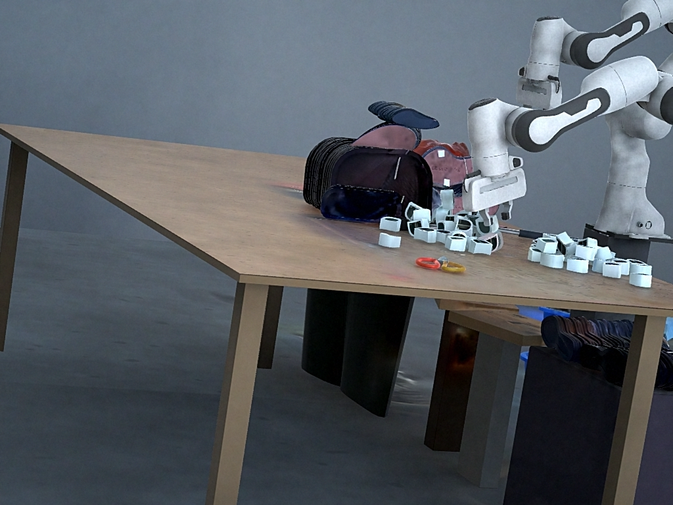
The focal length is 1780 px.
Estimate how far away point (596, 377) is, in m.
4.35
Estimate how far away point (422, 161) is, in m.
4.57
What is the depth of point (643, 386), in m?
3.86
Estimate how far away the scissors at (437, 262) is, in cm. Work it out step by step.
Physical span ≈ 10.4 cm
Edges: (417, 259), (464, 266)
Span in the image = √((464 − 417)² + (266 − 259)²) = 48 px
Distance = focal length × physical span ÷ span in the image = 1780 × 10.4 ÷ 48 = 385.7 cm
